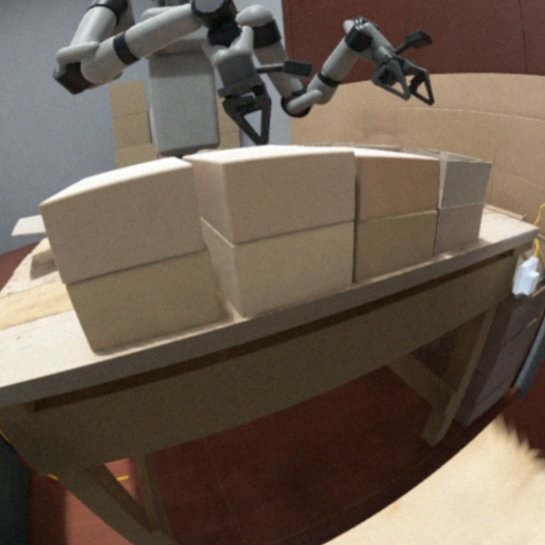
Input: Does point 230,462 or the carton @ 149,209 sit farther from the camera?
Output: point 230,462
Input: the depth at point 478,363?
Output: 619 millimetres
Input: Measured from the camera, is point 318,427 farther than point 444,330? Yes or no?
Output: yes
